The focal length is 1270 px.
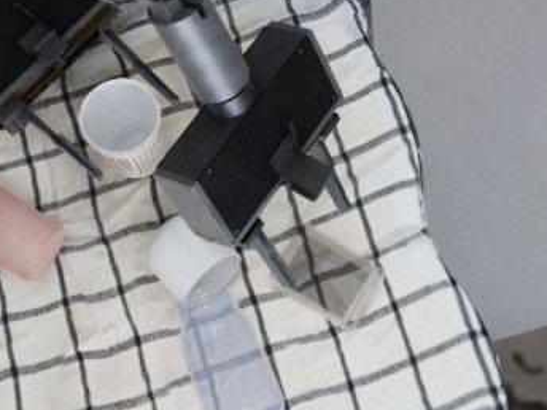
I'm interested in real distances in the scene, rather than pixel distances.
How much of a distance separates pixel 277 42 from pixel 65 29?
0.907 ft

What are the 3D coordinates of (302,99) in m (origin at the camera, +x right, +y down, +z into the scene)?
(0.023, -0.081, 0.986)

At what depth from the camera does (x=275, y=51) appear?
3.192 feet

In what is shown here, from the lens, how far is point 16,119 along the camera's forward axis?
117.0 centimetres

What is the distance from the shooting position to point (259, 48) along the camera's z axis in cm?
98.2

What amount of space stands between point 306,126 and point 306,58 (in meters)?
0.055

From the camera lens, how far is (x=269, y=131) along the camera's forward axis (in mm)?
965

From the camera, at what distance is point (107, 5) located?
118.4 centimetres

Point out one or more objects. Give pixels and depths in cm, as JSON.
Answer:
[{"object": "pink plastic cup", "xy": [21, 248], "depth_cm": 113.7}, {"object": "clear cup", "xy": [344, 277], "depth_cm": 110.7}, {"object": "checked paper cup", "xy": [120, 134], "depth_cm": 121.9}, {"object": "clear plastic bottle", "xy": [245, 377], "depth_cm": 107.7}]

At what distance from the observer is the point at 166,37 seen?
0.886 m

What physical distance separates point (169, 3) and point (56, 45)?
0.974 feet

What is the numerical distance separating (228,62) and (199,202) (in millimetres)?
104

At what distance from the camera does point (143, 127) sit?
122.0 cm

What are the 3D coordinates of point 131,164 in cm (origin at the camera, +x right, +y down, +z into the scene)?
(-12.9, -3.7, 116.2)

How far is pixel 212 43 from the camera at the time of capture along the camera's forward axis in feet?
2.928
